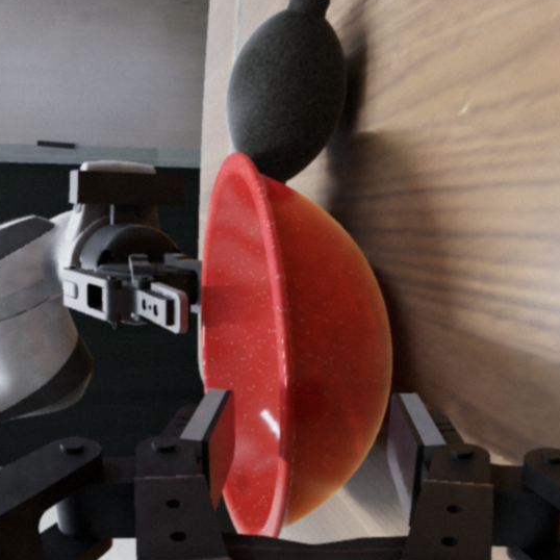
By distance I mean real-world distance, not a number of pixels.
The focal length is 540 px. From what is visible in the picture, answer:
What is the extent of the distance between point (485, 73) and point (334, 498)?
8.43 inches

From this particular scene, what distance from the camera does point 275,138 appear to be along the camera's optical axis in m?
0.219

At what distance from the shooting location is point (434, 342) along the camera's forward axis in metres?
0.173

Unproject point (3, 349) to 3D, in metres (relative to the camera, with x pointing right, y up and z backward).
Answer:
(-0.245, -0.068, -0.437)

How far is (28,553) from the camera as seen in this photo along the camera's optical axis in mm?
81

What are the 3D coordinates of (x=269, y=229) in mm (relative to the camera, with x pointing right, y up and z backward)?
(-3, 15, -156)

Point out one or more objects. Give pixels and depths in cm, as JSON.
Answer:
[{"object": "red bowl", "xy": [325, 413], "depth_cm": 15.7}, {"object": "black air blower", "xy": [303, 61], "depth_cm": 20.3}]

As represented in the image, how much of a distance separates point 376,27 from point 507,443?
165 mm

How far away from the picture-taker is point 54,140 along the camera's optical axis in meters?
1.626

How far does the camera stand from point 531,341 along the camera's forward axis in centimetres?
12.8

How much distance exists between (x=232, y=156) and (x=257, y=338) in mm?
115

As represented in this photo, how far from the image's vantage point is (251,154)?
0.230 meters

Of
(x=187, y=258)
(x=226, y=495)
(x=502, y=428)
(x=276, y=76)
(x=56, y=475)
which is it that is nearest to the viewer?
(x=56, y=475)

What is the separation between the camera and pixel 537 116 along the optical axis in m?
0.120

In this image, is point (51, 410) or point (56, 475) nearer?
point (56, 475)

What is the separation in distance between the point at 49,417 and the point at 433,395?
1.896 m

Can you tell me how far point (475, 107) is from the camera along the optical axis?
5.70 inches

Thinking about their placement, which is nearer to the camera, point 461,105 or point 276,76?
point 461,105
